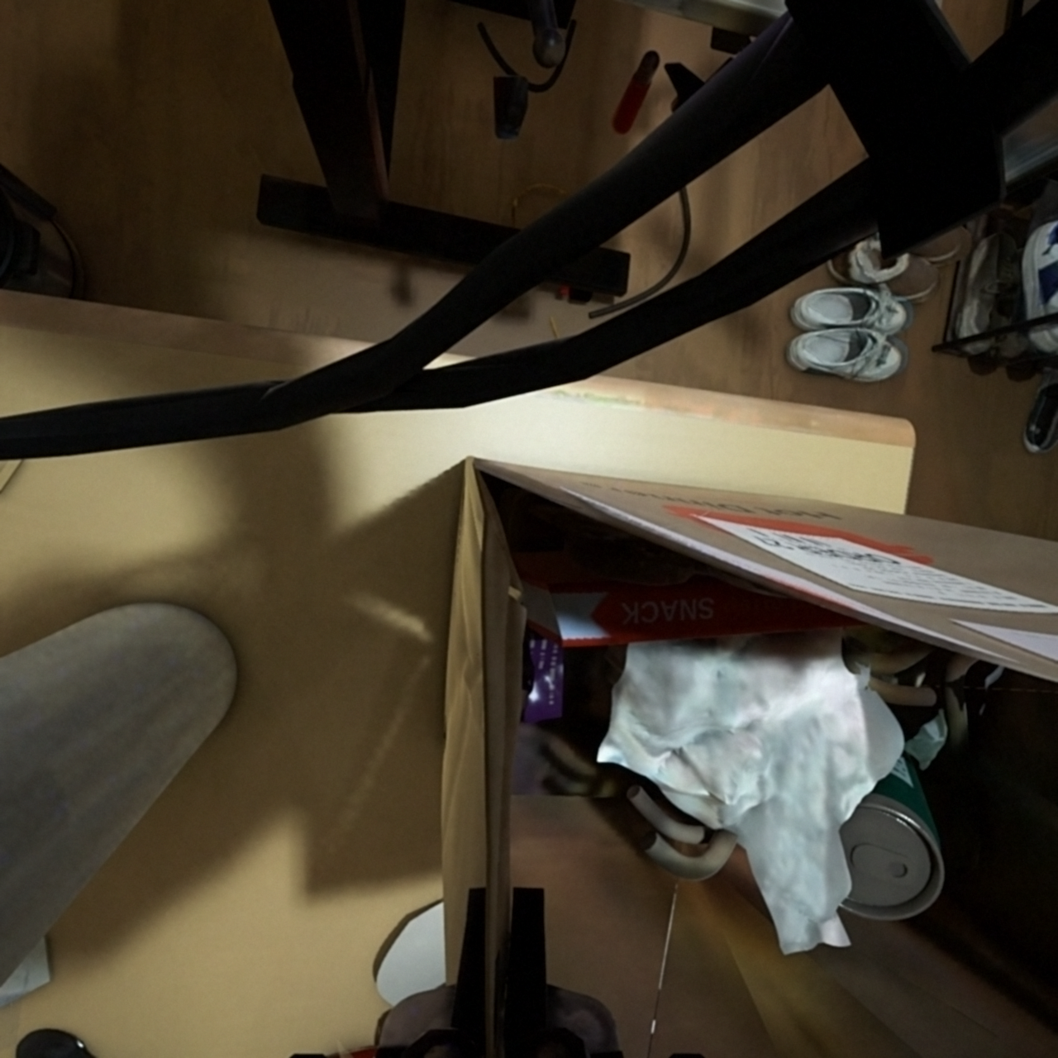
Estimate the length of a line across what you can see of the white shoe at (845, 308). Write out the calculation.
Real span: about 26.3 cm
Endpoints: (790, 306), (912, 311)
Span in the image = sqrt((912 - 790)^2 + (311 - 306)^2) = 122 px
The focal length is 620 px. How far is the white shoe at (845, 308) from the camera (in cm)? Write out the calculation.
Depth = focal length * real span / span in the image = 620 * 26.3 / 122 = 133.7 cm
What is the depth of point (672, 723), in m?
0.245
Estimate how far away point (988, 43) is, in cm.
133.4
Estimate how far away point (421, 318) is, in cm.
6.6
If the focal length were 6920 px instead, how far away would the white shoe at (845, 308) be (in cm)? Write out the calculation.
Depth = focal length * real span / span in the image = 6920 * 26.3 / 122 = 1491.8 cm
